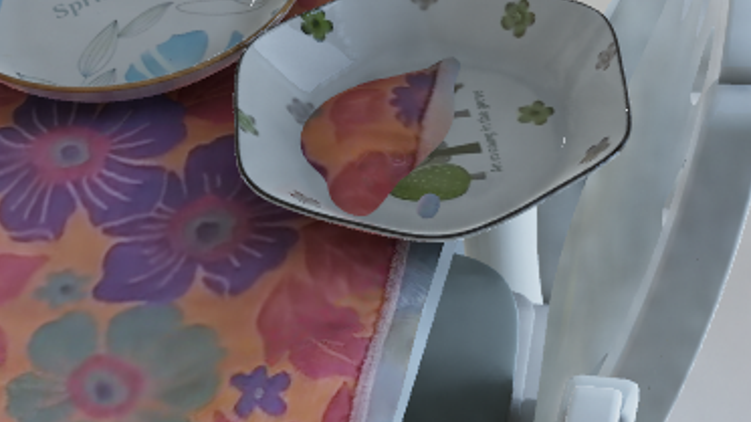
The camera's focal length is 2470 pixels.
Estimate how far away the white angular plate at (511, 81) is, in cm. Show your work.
Physical size: about 19.3 cm
Opposite edges: (234, 104), (629, 104)
Size in the image = 629 - 234 = 395 px
Depth = focal length * physical size / size in the image = 2470 * 19.3 / 395 = 120.7 cm
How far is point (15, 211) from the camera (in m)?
1.22
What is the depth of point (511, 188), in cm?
118.3
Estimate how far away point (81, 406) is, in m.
1.11
